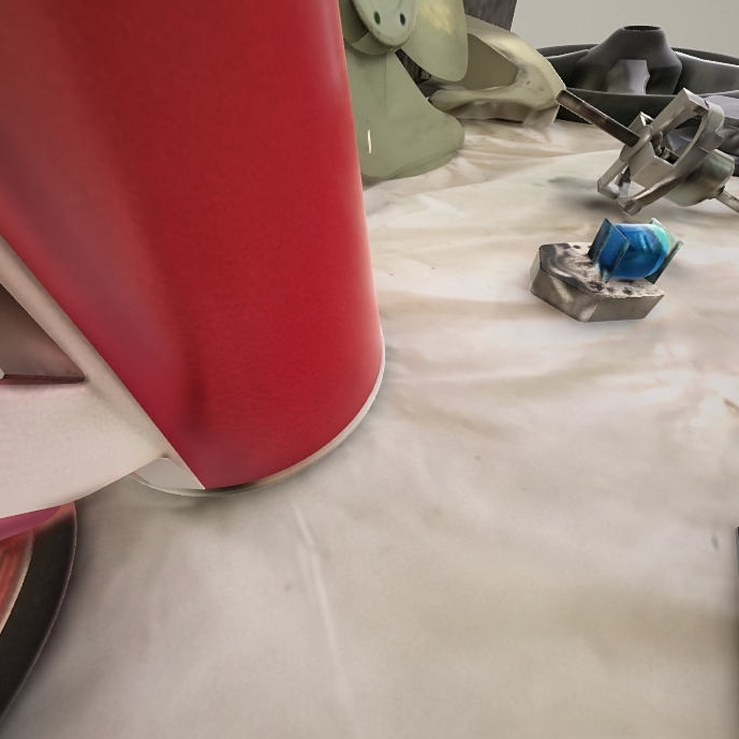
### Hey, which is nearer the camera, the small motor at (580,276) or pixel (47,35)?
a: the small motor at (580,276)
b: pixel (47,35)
b

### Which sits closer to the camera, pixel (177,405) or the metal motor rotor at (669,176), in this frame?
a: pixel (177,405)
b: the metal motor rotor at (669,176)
a

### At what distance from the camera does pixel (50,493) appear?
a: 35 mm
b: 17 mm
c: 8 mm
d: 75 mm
d

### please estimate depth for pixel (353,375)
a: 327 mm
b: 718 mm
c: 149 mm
c

